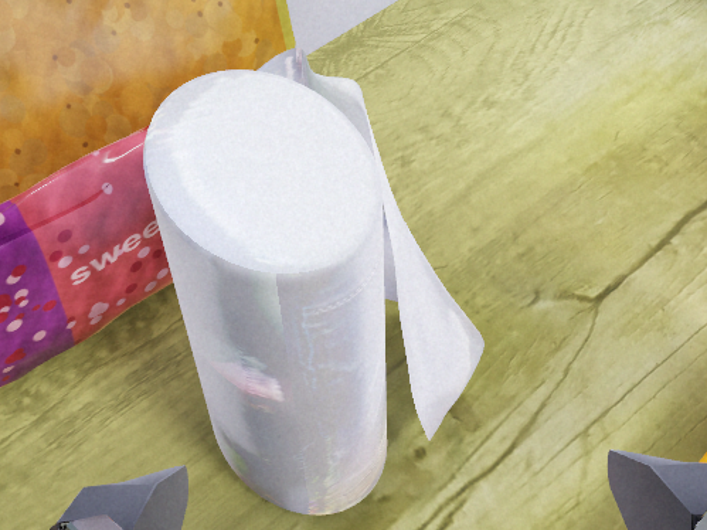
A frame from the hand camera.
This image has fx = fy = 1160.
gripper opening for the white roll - 8.1 centimeters
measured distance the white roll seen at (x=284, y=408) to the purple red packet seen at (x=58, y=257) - 11.3 centimeters
